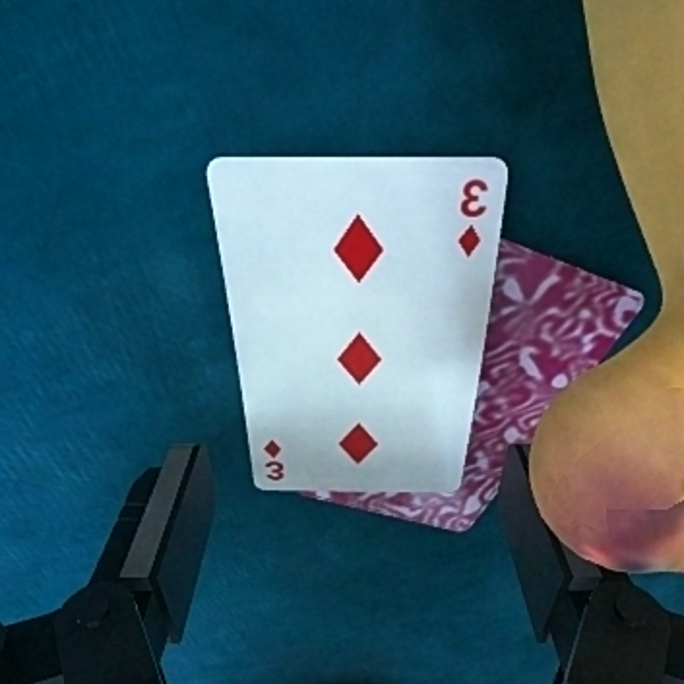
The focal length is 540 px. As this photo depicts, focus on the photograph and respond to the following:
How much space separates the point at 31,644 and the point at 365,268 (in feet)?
0.30

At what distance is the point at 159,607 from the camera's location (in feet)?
0.31

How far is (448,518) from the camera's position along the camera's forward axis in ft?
0.53

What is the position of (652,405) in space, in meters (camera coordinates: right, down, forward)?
(0.023, 0.005, 0.040)

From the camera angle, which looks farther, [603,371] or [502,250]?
[502,250]

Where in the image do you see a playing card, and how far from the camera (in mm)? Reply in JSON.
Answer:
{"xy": [409, 248], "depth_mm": 113}

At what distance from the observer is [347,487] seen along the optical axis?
147mm

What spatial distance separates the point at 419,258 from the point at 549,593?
70 mm

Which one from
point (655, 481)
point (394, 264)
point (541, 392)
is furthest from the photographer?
point (541, 392)

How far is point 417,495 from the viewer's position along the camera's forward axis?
0.508 feet

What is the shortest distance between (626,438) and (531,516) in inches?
2.95

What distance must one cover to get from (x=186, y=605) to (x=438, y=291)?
0.276ft

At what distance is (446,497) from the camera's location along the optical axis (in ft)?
0.51

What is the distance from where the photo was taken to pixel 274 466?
0.471ft

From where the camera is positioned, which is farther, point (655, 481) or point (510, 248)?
point (510, 248)

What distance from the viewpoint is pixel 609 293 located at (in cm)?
12.3

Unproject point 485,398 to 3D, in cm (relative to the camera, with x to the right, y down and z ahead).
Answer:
(3.7, 1.5, 13.7)

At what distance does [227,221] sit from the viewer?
0.366ft
